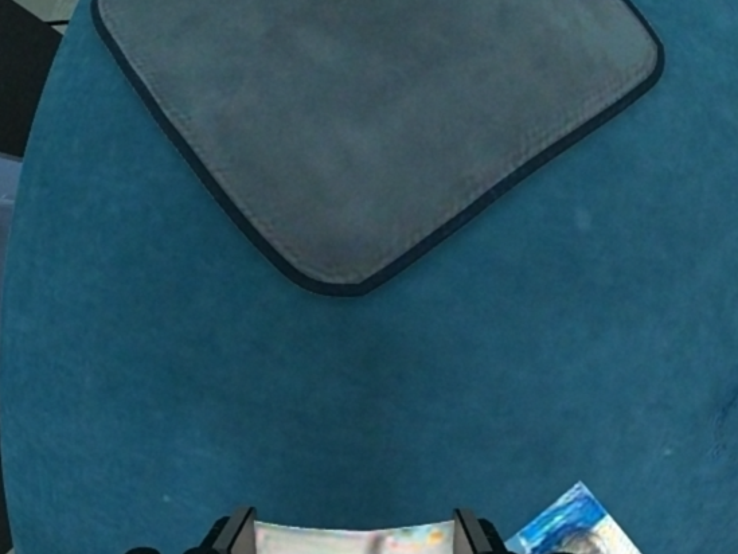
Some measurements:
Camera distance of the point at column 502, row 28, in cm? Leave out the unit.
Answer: 23.0
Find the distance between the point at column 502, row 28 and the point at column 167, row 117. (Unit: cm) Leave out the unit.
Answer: 20.5
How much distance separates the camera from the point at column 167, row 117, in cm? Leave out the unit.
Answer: 23.2
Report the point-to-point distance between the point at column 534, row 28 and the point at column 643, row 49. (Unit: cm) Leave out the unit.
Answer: 8.1
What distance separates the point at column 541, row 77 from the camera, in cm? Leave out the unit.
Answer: 23.2
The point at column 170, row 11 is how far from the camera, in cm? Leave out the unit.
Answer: 22.8
